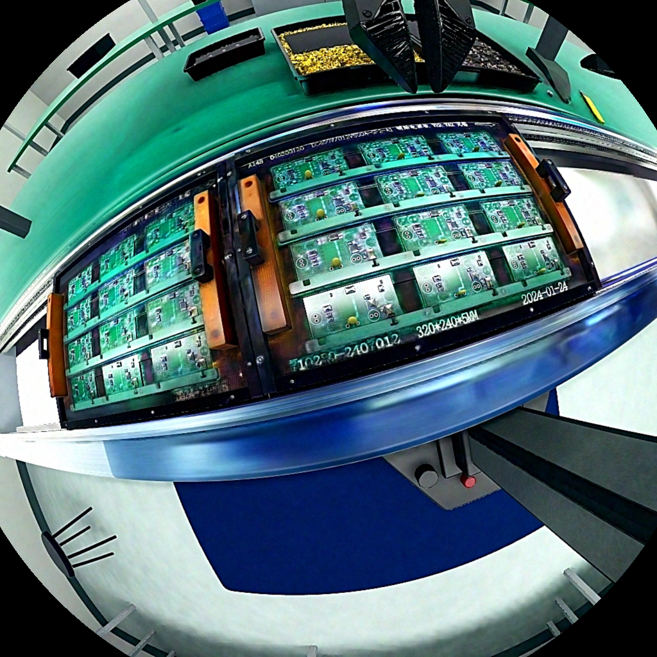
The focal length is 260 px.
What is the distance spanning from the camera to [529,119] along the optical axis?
196 mm

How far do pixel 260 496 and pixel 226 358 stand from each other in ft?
3.16

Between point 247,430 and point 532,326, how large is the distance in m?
0.24

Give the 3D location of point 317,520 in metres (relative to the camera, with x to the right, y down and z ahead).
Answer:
(-0.044, 0.752, 0.845)

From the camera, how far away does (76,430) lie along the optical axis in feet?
0.66

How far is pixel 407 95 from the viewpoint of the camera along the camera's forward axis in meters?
0.19

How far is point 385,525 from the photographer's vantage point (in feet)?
2.67

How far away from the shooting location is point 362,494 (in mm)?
843

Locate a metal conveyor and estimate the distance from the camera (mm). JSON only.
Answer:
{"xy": [403, 374], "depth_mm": 172}

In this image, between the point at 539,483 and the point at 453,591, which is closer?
the point at 539,483

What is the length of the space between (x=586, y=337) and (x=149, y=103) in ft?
2.34

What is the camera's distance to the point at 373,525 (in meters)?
0.82

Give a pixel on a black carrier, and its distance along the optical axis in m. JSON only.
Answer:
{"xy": [353, 353], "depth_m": 0.185}

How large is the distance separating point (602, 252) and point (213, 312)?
1.842 ft

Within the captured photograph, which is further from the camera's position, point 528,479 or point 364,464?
point 364,464

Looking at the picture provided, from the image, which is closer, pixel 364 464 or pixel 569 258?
pixel 569 258

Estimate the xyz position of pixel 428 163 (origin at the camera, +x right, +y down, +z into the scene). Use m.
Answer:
(0.091, -0.150, 0.196)

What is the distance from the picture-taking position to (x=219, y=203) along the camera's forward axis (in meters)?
0.22

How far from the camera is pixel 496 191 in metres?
0.18
